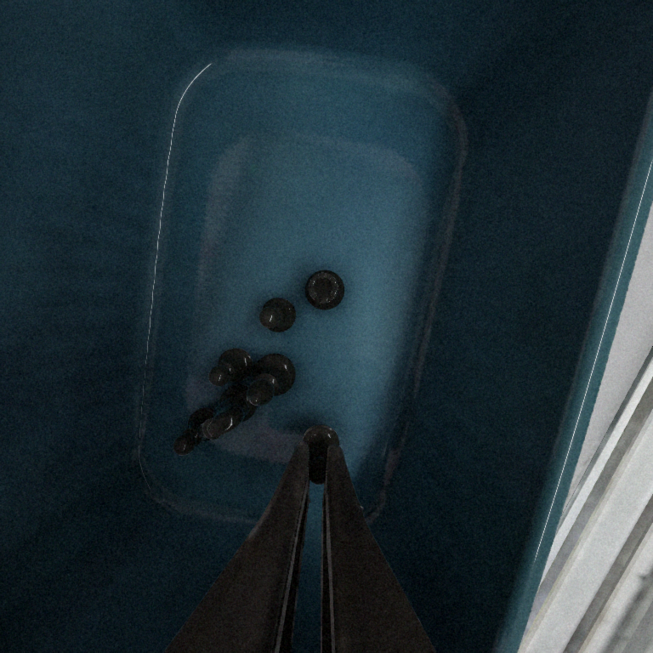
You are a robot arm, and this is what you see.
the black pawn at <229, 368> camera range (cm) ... 10.9
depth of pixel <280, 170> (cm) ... 11.5
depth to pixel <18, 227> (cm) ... 7.5
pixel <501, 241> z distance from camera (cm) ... 8.8
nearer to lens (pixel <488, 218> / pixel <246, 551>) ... pixel <246, 551>
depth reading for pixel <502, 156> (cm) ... 9.3
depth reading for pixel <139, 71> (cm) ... 9.6
